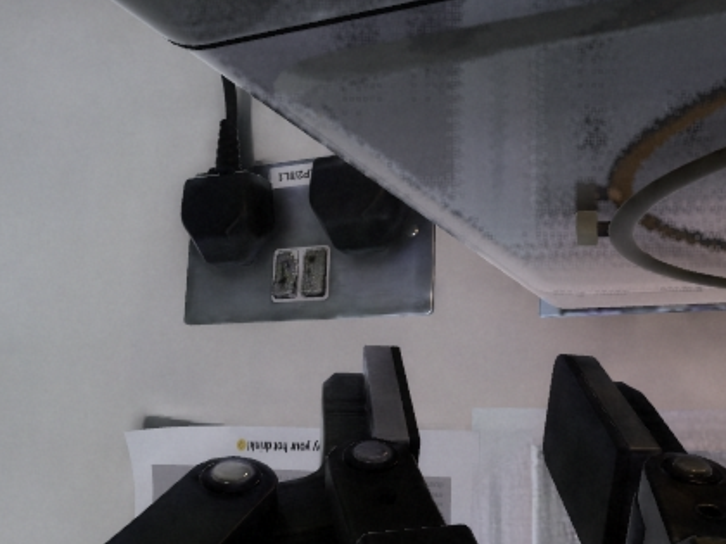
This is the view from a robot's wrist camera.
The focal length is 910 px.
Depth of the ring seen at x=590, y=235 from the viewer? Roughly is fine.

about 22 centimeters

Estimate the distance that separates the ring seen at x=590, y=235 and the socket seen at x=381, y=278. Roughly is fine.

about 23 centimeters

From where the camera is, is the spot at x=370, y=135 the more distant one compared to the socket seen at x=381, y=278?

no

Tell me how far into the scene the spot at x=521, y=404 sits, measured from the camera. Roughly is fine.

about 41 centimeters

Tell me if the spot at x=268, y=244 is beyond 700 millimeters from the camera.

no

